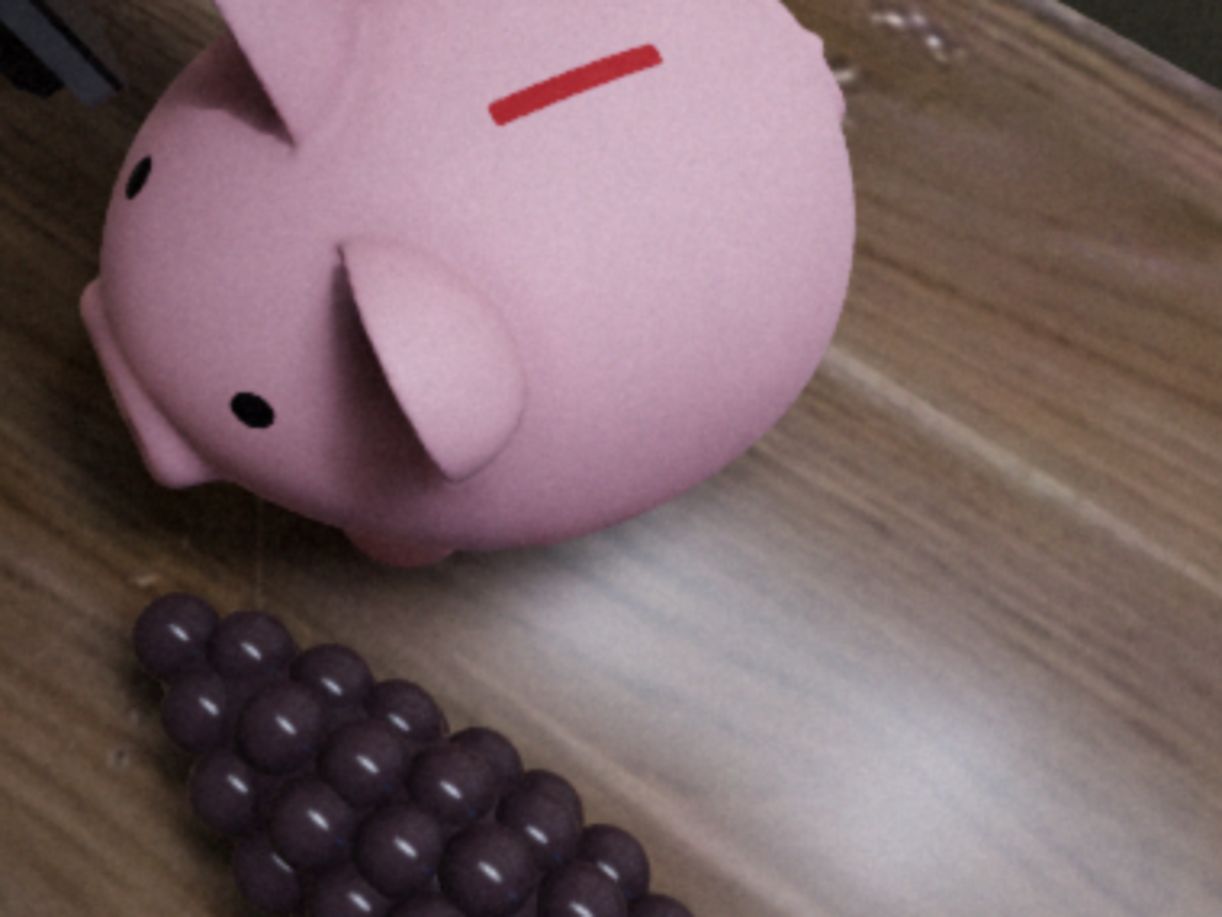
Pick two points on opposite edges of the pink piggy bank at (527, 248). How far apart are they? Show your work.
True span: about 12.9 cm
Edge pixels: (135, 138), (832, 335)
Apparent span = sqrt((832 - 135)^2 + (335 - 138)^2) = 724 px
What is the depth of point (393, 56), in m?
0.273
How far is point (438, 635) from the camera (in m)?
0.358
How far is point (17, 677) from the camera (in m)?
0.356
